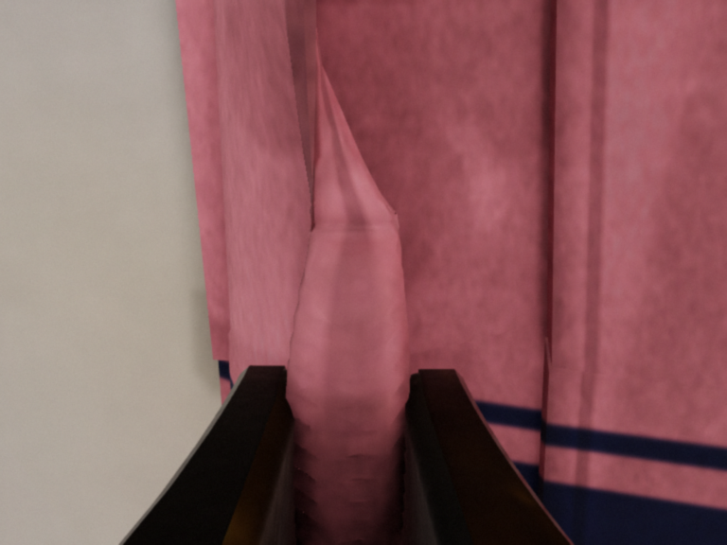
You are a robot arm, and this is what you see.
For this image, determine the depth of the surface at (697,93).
4.7 in
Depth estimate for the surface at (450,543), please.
2.4 in
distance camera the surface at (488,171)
5.4 in
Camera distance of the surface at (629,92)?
4.9 in
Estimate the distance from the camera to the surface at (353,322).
3.1 in
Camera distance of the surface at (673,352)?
5.2 in
